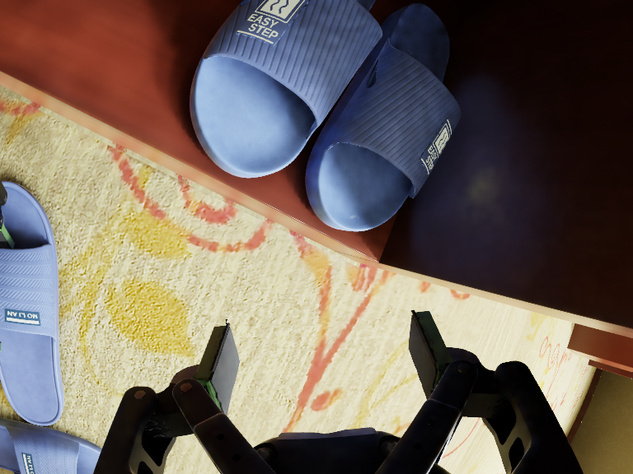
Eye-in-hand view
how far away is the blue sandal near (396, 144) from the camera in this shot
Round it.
approx. 24 cm
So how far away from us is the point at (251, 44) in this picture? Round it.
approx. 18 cm
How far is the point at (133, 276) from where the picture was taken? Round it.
approx. 28 cm
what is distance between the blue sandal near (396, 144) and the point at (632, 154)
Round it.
approx. 19 cm
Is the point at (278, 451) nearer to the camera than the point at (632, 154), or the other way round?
the point at (278, 451)
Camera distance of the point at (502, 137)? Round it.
approx. 25 cm
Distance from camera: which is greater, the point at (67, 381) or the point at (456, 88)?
the point at (456, 88)
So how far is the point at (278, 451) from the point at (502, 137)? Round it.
approx. 30 cm
